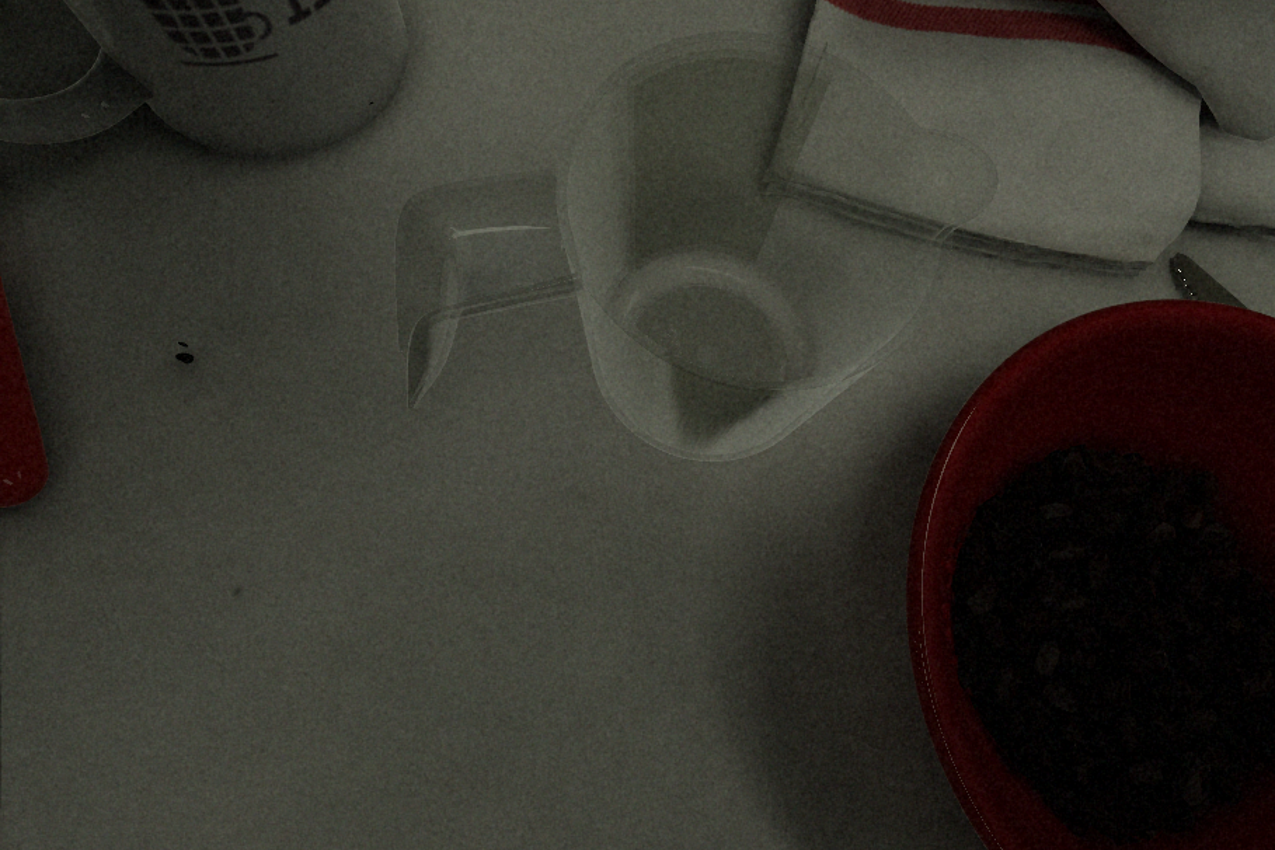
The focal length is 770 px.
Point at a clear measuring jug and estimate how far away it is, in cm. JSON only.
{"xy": [734, 167], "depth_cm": 20.2}
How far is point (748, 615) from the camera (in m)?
0.218
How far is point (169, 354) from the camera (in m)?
0.213
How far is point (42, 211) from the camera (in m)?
0.218
